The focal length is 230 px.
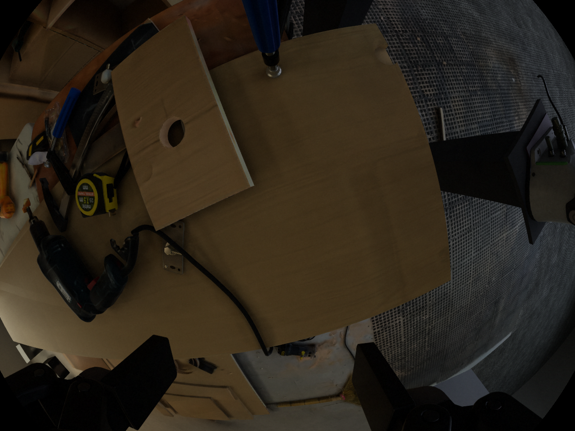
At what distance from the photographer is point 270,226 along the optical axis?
28.1 centimetres

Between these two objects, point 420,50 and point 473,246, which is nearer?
point 420,50

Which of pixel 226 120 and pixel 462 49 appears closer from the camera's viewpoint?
pixel 226 120

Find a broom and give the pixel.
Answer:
[348,390]

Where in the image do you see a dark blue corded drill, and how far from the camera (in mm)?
[80,281], 264 mm

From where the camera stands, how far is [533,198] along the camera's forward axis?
237 mm

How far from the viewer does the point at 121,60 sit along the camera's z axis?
0.235 m

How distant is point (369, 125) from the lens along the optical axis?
9.94 inches

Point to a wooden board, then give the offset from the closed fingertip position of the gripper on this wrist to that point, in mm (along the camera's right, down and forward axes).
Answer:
(147, 77), offset (-173, -243, 133)

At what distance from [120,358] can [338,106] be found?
675mm

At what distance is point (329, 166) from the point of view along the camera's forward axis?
0.867ft

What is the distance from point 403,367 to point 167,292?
1.890m

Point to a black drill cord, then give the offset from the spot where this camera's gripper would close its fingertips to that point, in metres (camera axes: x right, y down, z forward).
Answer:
(167, 239), offset (-0.144, -0.030, 0.178)

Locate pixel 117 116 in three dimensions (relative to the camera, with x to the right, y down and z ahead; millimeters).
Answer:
(-281, -163, 272)

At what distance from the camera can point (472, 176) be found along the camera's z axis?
1.478 feet

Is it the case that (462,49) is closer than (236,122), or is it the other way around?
(236,122)

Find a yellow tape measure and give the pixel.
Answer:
(95, 198)

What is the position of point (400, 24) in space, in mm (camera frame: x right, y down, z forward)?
(679, -1147, 877)

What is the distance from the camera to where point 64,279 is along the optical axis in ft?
0.797

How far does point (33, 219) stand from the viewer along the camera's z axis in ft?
0.829

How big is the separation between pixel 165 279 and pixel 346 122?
33.9cm

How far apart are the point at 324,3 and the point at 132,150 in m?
0.559
